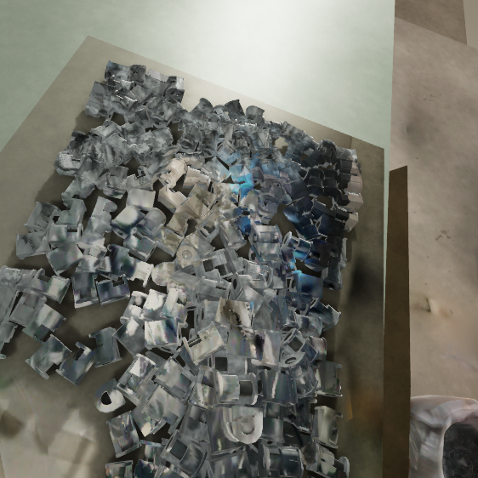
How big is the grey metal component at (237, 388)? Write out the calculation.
Real span ≈ 4.4 cm
Edges: (213, 388), (257, 388)
Apparent span = 257 - 213 = 44 px
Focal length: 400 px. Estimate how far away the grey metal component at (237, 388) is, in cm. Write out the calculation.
Depth = focal length · real span / apparent span = 400 · 4.4 / 44 = 40.0 cm
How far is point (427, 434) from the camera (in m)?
1.05
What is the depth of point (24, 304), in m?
0.46
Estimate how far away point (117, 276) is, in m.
0.50
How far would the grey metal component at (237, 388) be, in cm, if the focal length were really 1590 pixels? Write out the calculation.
Depth = focal length · real span / apparent span = 1590 · 4.4 / 44 = 159.0 cm
